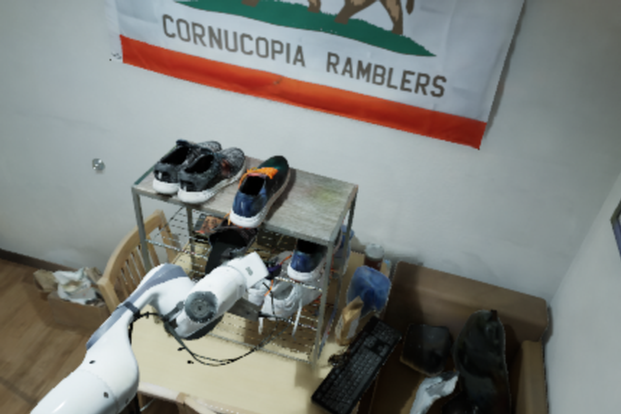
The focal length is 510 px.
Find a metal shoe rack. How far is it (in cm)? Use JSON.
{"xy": [309, 215], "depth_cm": 150.8}
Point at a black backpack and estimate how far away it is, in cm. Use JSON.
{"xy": [483, 390], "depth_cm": 200.1}
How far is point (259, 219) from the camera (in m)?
1.423
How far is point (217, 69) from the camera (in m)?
1.912
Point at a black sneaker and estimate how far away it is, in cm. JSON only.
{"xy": [169, 169], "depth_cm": 143.1}
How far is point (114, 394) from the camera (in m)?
0.890
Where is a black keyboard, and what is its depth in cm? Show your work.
Position in the image: (374, 333)
Edges: (335, 353), (373, 378)
Apparent span = √((373 − 335)² + (378 − 353)²) = 45 px
Actual span ≈ 16.6 cm
Depth = focal length × actual span ÷ apparent span = 510 × 16.6 ÷ 45 = 188.1 cm
